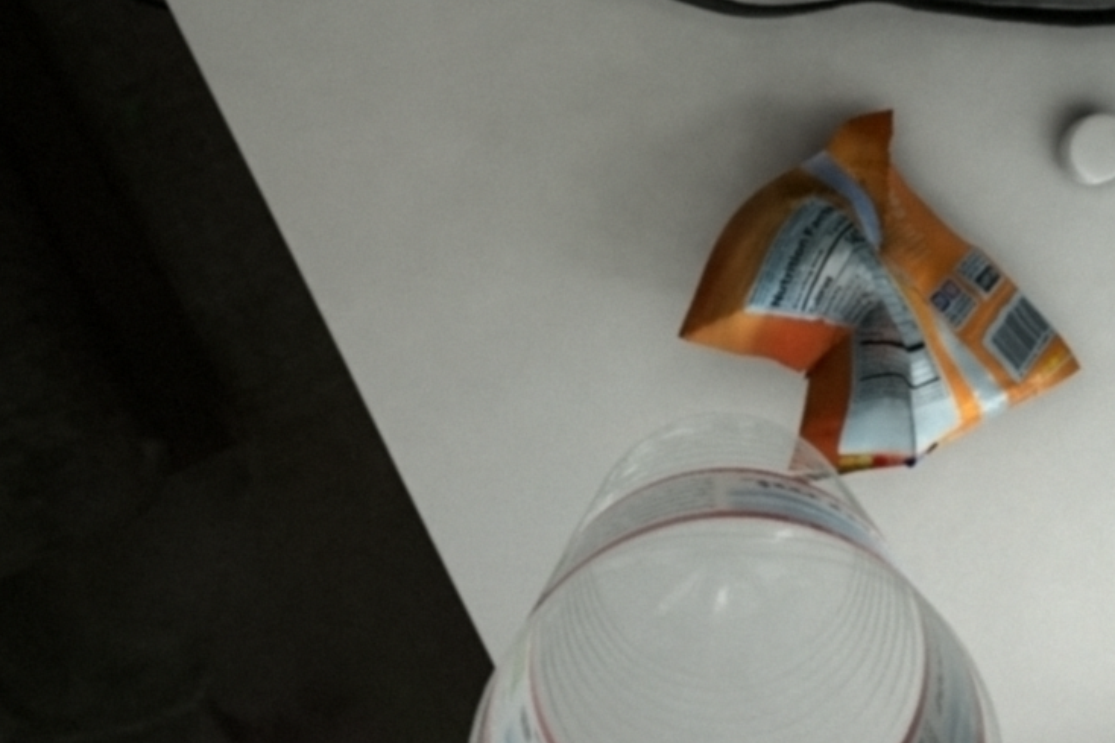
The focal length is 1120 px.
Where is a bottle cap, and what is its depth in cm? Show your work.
Location: (1088, 145)
Endpoints: (1086, 116), (1107, 180)
Size in pixels = √((1107 - 1086)² + (180 - 116)²) = 67 px
Actual size ≈ 2.7 cm
Depth = focal length · actual size / size in pixels = 1120 · 2.7 / 67 = 45.1 cm
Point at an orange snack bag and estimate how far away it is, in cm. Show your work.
Location: (875, 315)
Endpoints: (759, 188), (947, 441)
Size in pixels = √((947 - 759)² + (441 - 188)²) = 315 px
Actual size ≈ 12.1 cm
Depth = focal length · actual size / size in pixels = 1120 · 12.1 / 315 = 43.0 cm
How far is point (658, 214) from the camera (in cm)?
46.9
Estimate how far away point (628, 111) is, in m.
0.460
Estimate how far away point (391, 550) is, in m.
1.257
